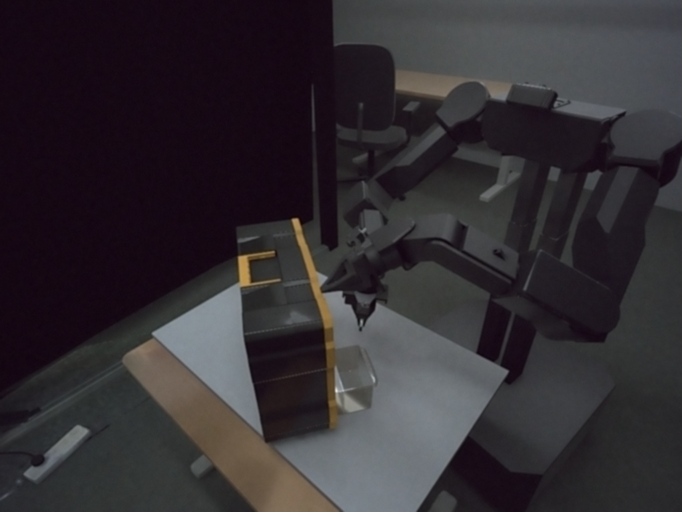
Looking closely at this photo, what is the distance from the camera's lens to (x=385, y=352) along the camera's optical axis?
1.04 meters

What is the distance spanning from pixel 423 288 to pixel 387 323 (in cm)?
116.6

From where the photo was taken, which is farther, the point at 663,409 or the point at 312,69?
the point at 312,69

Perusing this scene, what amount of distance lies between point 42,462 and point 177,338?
0.84 meters

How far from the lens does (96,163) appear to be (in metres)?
1.56

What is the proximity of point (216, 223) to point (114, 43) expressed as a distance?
0.91 meters

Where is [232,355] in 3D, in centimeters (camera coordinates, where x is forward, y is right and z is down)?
(104.0, -28.1, 25.5)

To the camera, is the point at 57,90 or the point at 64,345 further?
the point at 64,345

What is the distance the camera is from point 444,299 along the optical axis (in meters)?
2.16

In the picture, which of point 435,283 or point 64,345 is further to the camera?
point 435,283

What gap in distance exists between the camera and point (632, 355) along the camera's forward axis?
5.970ft

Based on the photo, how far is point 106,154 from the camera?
1.59m

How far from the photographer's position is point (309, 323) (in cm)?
68.0

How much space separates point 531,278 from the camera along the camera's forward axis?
0.62 m

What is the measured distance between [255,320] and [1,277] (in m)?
1.32

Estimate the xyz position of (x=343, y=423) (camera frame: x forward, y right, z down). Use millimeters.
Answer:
(872, 6, 361)

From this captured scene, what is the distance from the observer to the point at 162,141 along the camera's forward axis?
5.642ft

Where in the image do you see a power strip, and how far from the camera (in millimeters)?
(40, 464), 1403 millimeters
